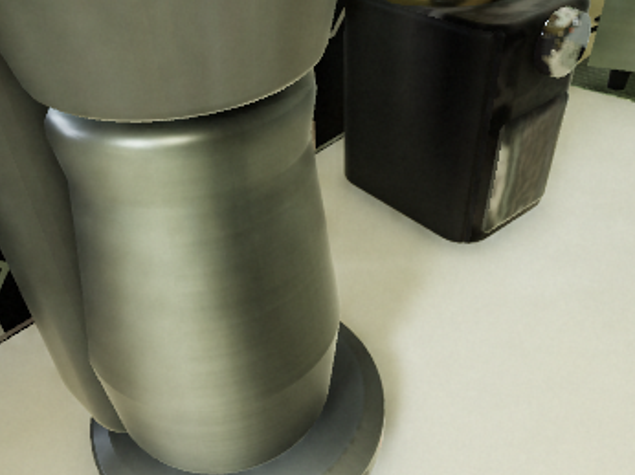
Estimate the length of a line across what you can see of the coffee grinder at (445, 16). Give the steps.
Physical size ≈ 16.3 cm
Endpoints: (345, 15), (590, 18)
Size in the image = √((590 - 345)² + (18 - 15)²) = 245 px
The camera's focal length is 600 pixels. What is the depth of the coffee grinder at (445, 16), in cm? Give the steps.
Distance from the camera = focal length × physical size / size in the image = 600 × 16.3 / 245 = 39.9 cm
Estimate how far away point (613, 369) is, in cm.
36.5
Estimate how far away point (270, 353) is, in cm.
24.5
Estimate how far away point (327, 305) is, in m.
0.27
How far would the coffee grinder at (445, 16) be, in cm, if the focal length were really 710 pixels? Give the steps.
Distance from the camera = focal length × physical size / size in the image = 710 × 16.3 / 245 = 47.2 cm
